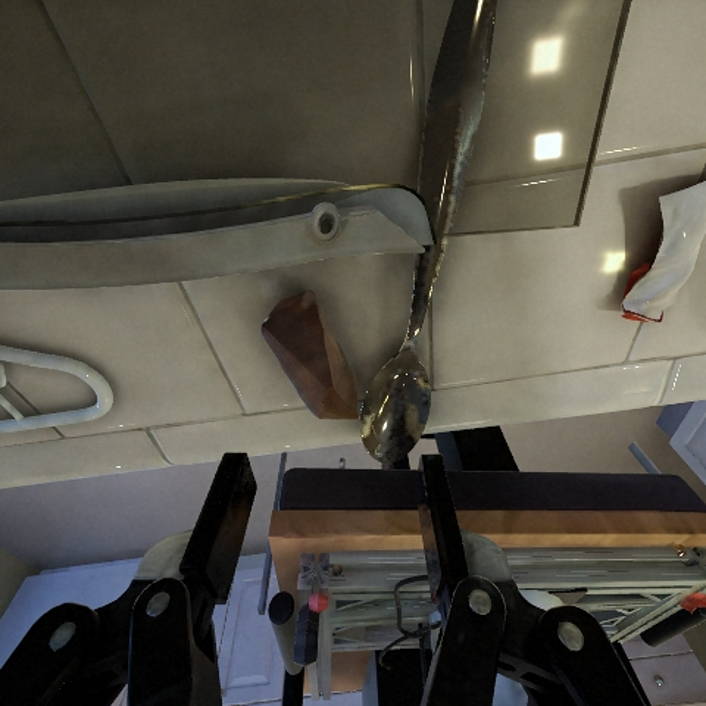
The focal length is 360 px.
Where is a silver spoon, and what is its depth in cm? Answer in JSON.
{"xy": [406, 378], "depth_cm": 20.2}
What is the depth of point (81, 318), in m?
0.169
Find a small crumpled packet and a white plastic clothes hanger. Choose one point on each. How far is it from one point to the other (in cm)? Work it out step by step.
Small crumpled packet: at (652, 291), depth ≈ 17.0 cm
White plastic clothes hanger: at (5, 353), depth ≈ 17.0 cm
Offset in the image plane ≈ 30.4 cm
Depth offset = 17.0 - 17.0 = 0.0 cm
Distance = √(offset in the image plane² + depth offset²) = √(30.4² + 0.0²) = 30.4 cm
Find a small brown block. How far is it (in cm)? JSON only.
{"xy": [293, 330], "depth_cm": 14.9}
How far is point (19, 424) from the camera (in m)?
0.198
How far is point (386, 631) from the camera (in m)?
0.531
